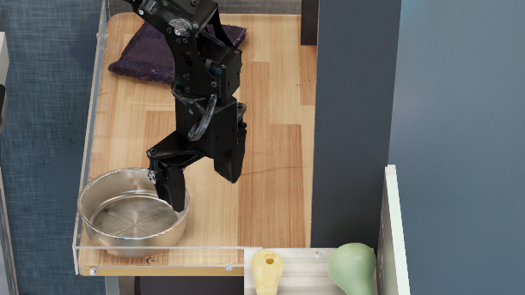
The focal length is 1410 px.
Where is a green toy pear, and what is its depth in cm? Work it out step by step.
Pixel: (349, 257)
Endpoints: (330, 276), (372, 278)
Apparent size = sqrt((372 - 330)^2 + (278 - 276)^2) = 42 px
True size: about 3.5 cm
Depth = focal length * true size / apparent size = 1410 * 3.5 / 42 = 117.5 cm
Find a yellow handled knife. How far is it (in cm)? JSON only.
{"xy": [267, 265], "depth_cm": 116.9}
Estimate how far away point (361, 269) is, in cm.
114.3
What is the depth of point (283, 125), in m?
1.363
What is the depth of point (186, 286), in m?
1.236
